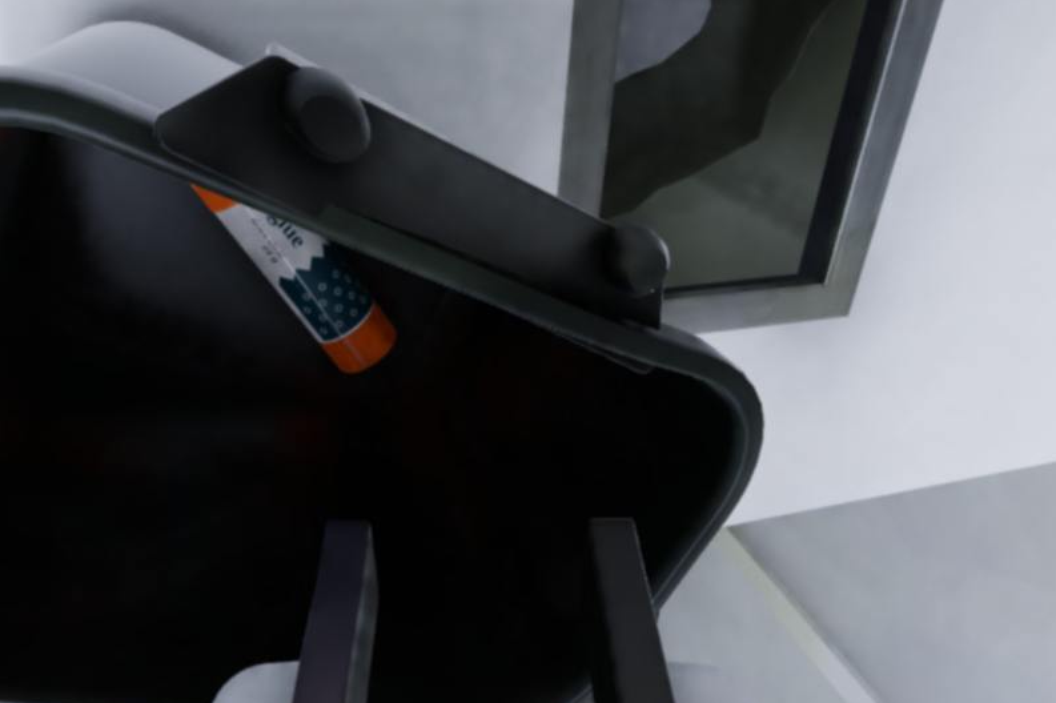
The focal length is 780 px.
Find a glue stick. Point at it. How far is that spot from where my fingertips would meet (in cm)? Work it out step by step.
Where the fingertips would meet: at (480, 554), depth ~ 14.0 cm
Glue stick: at (317, 276), depth ~ 27.7 cm
Ahead = object depth - fingertip depth = 27.7 - 14.0 = 13.7 cm
Right of the fingertips ~ -5.5 cm
Down from the fingertips ~ -6.8 cm
Straight-line distance = sqrt(ahead**2 + right**2 + down**2) = sqrt(13.7**2 + (-5.5)**2 + (-6.8)**2) = 16.3 cm
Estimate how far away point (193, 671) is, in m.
0.183
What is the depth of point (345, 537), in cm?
12.8
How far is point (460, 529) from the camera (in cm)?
27.2
